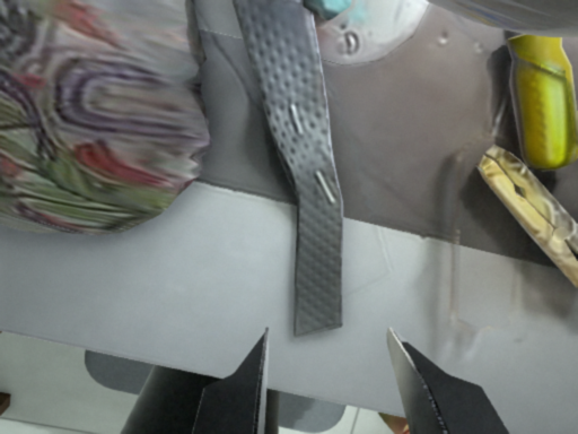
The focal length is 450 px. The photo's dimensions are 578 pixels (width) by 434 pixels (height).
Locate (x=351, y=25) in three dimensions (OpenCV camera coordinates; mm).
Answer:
(22, -68, 158)

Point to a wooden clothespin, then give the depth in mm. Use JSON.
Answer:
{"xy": [533, 208], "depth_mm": 165}

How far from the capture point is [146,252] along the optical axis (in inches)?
7.20

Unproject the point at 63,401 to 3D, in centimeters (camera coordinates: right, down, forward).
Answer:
(-55.6, 45.6, 110.1)

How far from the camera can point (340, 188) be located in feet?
0.572

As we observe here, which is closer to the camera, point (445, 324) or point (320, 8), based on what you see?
point (320, 8)

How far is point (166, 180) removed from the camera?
16.1 cm

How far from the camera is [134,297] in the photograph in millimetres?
189

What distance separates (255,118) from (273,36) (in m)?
0.029

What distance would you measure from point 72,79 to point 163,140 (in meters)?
0.033

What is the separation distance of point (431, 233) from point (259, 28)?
102 millimetres

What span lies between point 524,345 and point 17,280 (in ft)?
0.715

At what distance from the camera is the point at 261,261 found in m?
0.184

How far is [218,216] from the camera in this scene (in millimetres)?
178

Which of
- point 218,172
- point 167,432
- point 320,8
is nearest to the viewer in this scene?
point 320,8

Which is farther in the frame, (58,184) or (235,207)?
(235,207)

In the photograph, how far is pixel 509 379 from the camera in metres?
0.198

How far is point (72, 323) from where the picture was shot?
192mm

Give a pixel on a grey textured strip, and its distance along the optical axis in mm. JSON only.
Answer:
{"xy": [320, 262], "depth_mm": 179}
